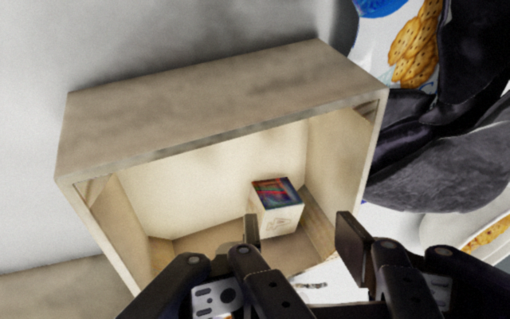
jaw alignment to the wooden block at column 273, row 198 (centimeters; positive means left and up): 0.7, 0.1
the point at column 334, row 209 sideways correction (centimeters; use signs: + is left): -3.2
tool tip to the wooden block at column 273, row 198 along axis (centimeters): 4.4
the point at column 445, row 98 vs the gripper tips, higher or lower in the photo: higher
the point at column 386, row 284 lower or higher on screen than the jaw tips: lower
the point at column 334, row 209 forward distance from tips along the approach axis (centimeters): 3.5
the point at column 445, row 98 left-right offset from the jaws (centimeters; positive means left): -8.9
